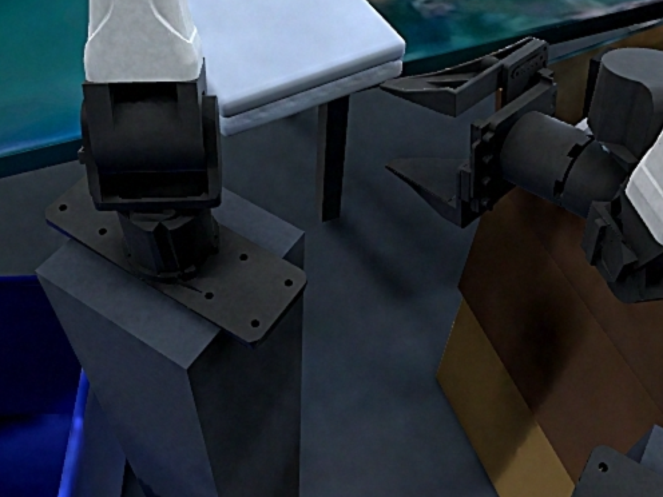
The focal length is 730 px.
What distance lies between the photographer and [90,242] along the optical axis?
54.4cm

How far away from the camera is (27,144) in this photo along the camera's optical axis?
605 mm

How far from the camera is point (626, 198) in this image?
17.19 inches

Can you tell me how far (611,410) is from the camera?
78.1cm

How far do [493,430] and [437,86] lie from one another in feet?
2.392

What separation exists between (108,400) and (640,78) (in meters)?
0.525

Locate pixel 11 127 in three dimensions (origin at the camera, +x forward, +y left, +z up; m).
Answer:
(0.615, 0.266, 0.101)

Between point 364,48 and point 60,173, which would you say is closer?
point 364,48

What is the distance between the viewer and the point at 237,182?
1561 mm

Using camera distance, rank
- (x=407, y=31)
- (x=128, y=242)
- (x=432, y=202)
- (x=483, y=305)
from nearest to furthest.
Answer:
(x=128, y=242) < (x=432, y=202) < (x=407, y=31) < (x=483, y=305)

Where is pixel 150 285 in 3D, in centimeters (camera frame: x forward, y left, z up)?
(52.7, 12.9, -2.6)

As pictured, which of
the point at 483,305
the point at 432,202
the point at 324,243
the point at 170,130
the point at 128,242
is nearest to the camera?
the point at 170,130

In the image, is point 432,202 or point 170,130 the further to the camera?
point 432,202

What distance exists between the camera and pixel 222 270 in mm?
534

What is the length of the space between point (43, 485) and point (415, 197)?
879 mm

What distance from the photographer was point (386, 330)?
1.365 m

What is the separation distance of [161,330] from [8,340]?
0.657 meters

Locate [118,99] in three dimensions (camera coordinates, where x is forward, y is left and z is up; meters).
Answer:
(0.443, 0.128, 0.090)

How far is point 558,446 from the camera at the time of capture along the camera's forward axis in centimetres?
92.1

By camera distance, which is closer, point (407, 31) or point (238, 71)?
point (238, 71)

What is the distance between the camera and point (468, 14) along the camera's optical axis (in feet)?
2.412

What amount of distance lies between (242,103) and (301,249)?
5.02 inches

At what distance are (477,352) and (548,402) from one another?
20.3cm
